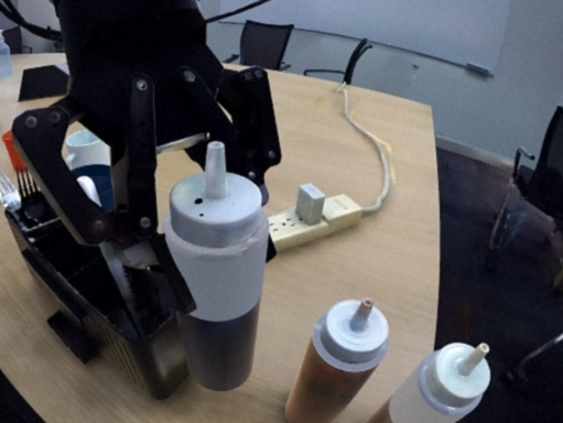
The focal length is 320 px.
If I'm looking through this camera, how far away is the white capped bottle seen at (235, 327)?

15.5 cm

Determine the distance from the white capped bottle seen at (235, 327) to point (6, 255).

43.3 cm

The fork seen at (14, 206) — depth?

28.3 cm

Give me the direct distance from the fork seen at (14, 206) to point (394, 151).

80.3 cm

